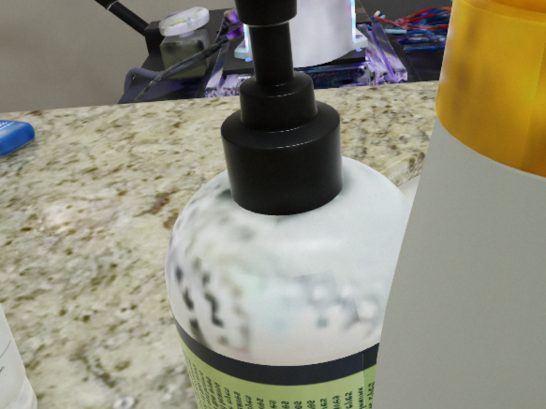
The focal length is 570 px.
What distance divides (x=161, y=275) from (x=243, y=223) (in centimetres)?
20.9

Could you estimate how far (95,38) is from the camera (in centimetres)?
156.5

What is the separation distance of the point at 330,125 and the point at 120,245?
258 mm

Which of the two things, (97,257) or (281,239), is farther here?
(97,257)

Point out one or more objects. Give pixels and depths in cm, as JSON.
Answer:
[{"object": "small blue container", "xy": [21, 134], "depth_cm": 49.2}]

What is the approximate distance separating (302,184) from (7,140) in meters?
0.43

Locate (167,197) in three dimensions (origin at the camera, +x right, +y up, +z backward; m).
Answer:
(-0.073, 0.005, -0.397)

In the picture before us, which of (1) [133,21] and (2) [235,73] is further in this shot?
(1) [133,21]

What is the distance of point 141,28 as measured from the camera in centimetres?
113.1

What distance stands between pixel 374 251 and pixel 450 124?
6.4 cm

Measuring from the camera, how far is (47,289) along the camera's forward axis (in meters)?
0.33

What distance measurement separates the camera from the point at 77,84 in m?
1.64

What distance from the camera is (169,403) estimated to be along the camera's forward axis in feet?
0.81

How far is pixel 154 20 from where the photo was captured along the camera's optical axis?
1526mm

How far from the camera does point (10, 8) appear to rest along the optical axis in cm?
153.8

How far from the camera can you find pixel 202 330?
128mm

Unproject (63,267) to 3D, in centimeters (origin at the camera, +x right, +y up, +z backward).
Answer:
(-12.4, -3.7, -34.2)

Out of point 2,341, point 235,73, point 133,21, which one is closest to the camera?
point 2,341
